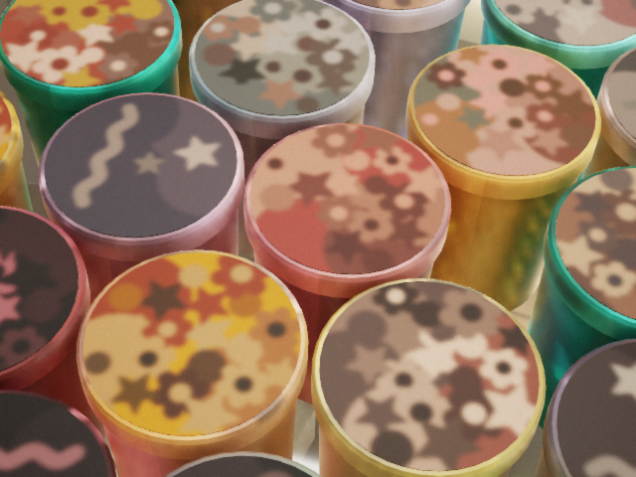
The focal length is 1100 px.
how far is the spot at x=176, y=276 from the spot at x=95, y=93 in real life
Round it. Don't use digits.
six centimetres
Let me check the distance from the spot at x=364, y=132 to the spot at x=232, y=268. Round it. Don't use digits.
five centimetres
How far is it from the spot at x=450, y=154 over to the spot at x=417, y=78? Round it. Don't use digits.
three centimetres
